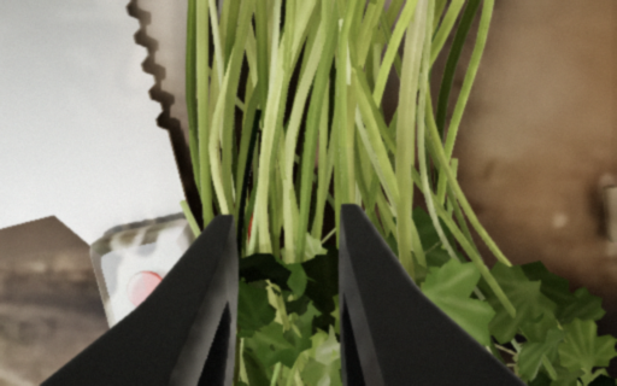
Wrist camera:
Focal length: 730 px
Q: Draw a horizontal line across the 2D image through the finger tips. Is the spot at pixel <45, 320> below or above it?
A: Below
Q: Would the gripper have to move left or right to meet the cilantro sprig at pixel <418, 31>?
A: Right
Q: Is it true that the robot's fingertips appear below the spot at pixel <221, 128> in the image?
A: Yes
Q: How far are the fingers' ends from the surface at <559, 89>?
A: Around 3.8 inches
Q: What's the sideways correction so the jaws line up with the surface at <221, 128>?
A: Left 0.7 inches
